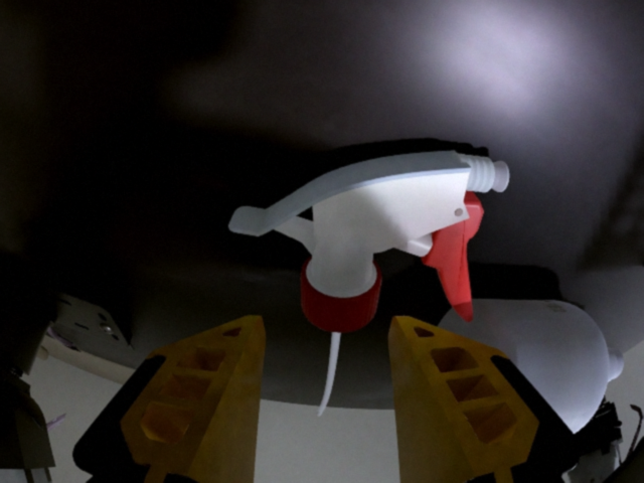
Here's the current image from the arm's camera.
Query: Estimate how far from the lens pixel x=554, y=147 is. Use mm. Return JSON.
Result: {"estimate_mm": 82}
Query: Is pixel x=59, y=128 set back farther from the camera than pixel x=300, y=395? Return JSON.
Result: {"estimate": false}
Query: how far pixel x=59, y=128 from pixel x=158, y=192
Use mm. Return JSON.
Result: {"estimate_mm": 51}
Query: Which is the closer of the two, pixel x=158, y=192 or pixel x=511, y=54? Return JSON.
Result: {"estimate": "pixel x=511, y=54"}
Query: Tell me the distance from the viewpoint to pixel x=331, y=68. Use mm. Return JSON.
Result: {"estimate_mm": 72}
